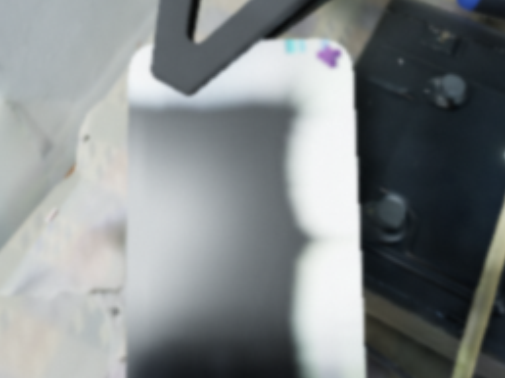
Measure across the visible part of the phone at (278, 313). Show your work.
Physical size ~ 7.0 cm
Opposite edges: (127, 313), (362, 313)
Size in pixels = 362 - 127 = 235 px
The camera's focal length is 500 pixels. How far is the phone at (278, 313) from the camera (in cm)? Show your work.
Distance from the camera = focal length * physical size / size in pixels = 500 * 7.0 / 235 = 14.9 cm
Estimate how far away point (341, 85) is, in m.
0.15
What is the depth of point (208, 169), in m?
0.15
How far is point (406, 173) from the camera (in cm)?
28.0
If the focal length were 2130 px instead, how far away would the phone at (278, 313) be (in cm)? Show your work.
Distance from the camera = focal length * physical size / size in pixels = 2130 * 7.0 / 235 = 63.4 cm
